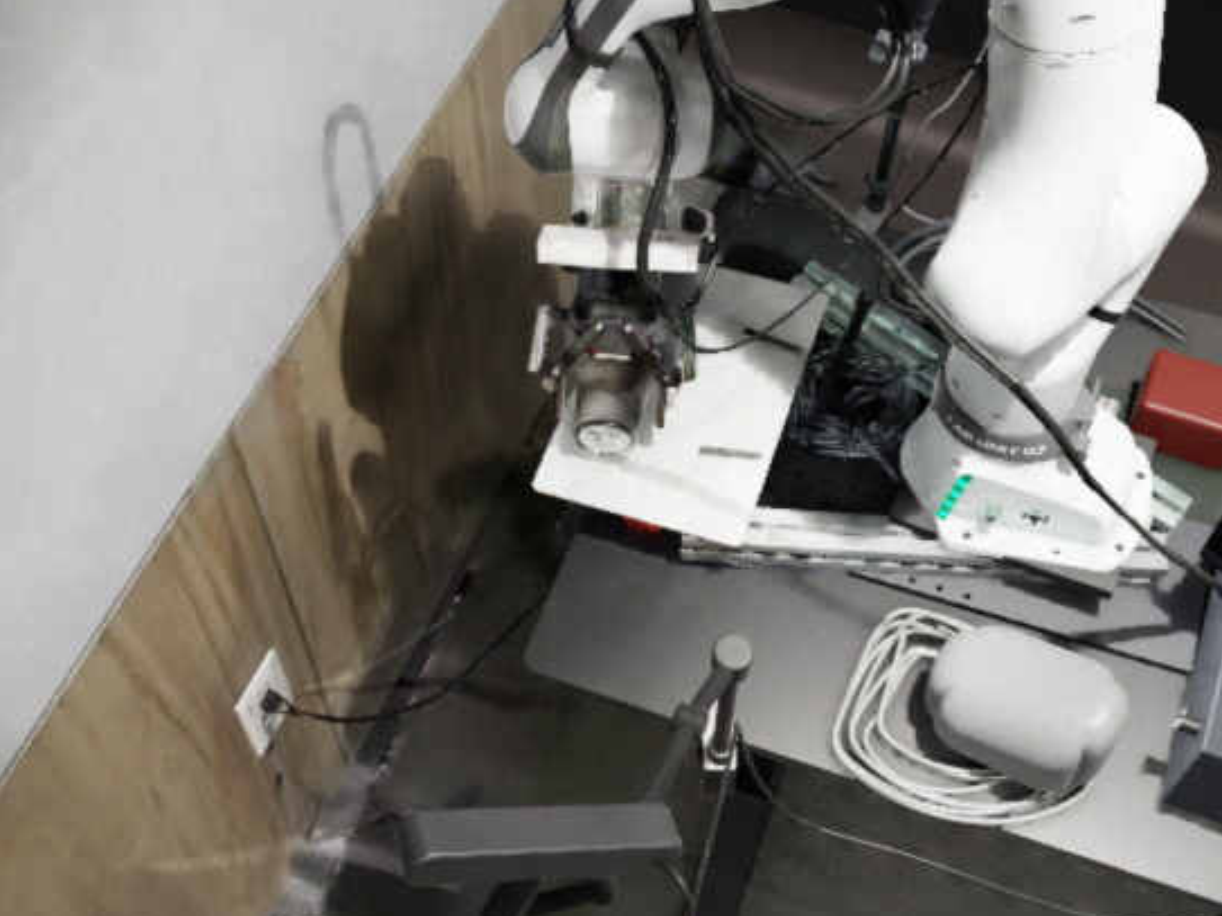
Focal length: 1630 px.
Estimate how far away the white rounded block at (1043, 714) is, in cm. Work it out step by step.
True size ~ 15.9 cm
Edge pixels: (934, 660), (1112, 749)
Size in pixels = sqrt((1112 - 934)**2 + (749 - 660)**2) = 199 px
Depth = focal length * true size / size in pixels = 1630 * 15.9 / 199 = 130.2 cm
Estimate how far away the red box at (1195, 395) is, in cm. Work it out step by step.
True size ~ 9.4 cm
Edge pixels: (1177, 458), (1206, 362)
Size in pixels = sqrt((1206 - 1177)**2 + (458 - 362)**2) = 100 px
Depth = focal length * true size / size in pixels = 1630 * 9.4 / 100 = 153.2 cm
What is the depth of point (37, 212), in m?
1.167
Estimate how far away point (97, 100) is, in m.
1.190
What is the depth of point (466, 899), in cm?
225.5
